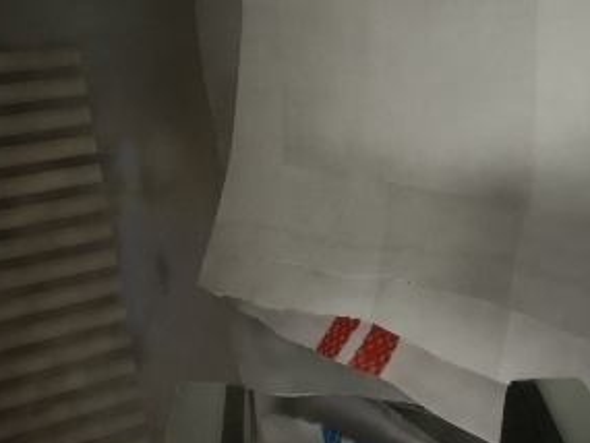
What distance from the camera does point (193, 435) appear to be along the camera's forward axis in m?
0.067

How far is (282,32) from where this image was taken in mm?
189

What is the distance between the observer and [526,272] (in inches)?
4.84

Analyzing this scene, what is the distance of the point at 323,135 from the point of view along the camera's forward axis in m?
0.179

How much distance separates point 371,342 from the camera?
172 mm

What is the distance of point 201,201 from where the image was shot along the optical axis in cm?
33.8

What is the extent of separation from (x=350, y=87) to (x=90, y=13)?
17.9 cm

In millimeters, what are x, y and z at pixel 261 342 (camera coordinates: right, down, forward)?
(-9, 34, 223)

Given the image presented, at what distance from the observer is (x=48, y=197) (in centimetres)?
30.9

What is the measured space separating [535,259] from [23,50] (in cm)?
23.5

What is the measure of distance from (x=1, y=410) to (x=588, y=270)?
0.839 ft

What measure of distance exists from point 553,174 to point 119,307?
0.235 m

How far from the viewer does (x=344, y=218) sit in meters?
0.175

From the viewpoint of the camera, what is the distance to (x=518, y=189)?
127mm

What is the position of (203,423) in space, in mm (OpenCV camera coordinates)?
(-8, 17, 69)

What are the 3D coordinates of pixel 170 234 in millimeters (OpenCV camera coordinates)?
(-51, 6, 333)
